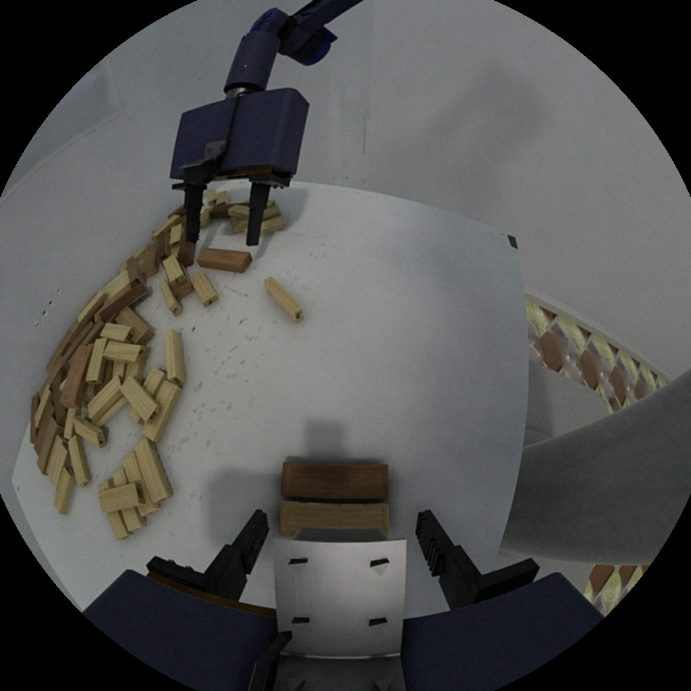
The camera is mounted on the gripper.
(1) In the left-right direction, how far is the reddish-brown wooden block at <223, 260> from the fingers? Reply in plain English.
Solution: Maybe 13.1 centimetres left.
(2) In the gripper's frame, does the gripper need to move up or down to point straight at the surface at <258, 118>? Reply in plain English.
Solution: It's up.
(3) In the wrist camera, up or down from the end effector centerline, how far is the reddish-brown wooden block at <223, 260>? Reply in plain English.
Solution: 19.3 centimetres up in the wrist view.
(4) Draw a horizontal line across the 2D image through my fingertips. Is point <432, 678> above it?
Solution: No.
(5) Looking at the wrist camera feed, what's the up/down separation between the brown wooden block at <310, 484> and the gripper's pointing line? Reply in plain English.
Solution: A correction of 1.3 centimetres up.
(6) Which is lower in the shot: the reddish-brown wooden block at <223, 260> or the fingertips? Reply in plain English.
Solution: In the shot, the fingertips appear lower than the reddish-brown wooden block at <223, 260>.
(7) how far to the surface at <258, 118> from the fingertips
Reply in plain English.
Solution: About 31.6 centimetres straight-line.
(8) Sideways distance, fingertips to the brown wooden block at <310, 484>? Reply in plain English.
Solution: Probably 2.1 centimetres left.
